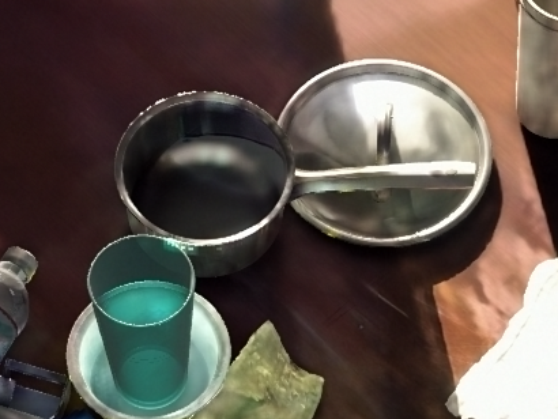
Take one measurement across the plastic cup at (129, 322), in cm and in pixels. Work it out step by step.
Actual size ≈ 7.7 cm
Edges: (96, 322), (191, 322)
Apparent size = 191 - 96 = 95 px
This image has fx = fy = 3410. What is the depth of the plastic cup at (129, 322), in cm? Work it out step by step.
Depth = focal length · actual size / apparent size = 3410 · 7.7 / 95 = 276.4 cm
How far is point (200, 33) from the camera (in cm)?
305.1
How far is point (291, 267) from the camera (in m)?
2.947
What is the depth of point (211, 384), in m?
2.823
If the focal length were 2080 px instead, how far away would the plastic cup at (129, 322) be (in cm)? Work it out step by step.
Depth = focal length · actual size / apparent size = 2080 · 7.7 / 95 = 168.6 cm
